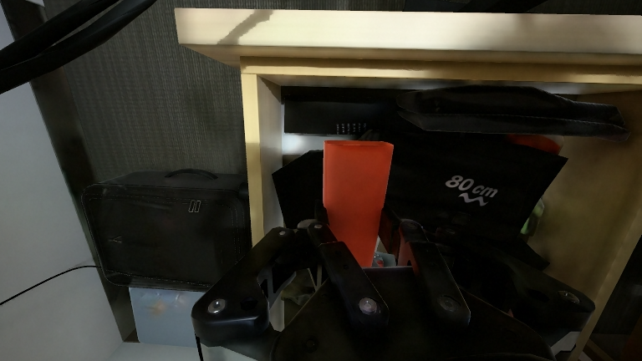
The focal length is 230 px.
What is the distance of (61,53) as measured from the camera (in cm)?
6.4

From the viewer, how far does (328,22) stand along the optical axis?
5.14 inches

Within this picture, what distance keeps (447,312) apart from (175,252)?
0.843m

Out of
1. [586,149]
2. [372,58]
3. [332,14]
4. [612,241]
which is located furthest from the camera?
[586,149]

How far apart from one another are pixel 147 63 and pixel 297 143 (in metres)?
0.821

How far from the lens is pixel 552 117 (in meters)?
0.175

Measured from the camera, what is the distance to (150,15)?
0.715 meters

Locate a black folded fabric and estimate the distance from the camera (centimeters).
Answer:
(532, 117), 17.4 centimeters

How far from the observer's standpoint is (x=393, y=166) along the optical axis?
211mm

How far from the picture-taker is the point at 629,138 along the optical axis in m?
0.190

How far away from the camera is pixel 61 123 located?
0.765 m

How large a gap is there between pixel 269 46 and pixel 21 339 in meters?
1.151

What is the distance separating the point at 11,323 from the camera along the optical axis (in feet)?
2.131

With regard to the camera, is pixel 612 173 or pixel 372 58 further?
pixel 612 173

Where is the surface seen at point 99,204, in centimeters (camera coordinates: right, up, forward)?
(-66.5, -7.2, 68.1)

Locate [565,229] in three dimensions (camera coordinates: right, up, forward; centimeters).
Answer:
(25.7, -5.1, 23.8)

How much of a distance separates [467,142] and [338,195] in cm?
13.5

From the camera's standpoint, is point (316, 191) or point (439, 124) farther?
point (316, 191)
